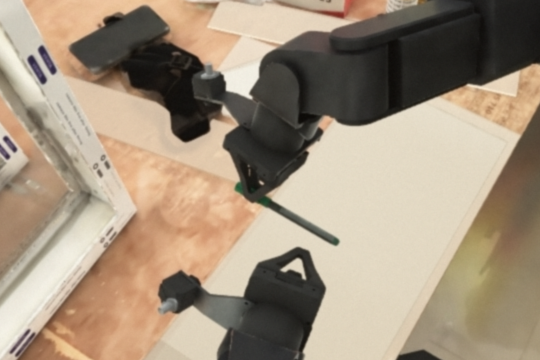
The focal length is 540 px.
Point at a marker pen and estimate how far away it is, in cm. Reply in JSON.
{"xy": [324, 235], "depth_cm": 60.8}
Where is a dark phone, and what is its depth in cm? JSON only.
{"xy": [141, 27], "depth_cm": 82.9}
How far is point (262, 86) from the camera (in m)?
0.492
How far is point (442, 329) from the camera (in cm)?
160.1
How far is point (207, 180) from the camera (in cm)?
74.2
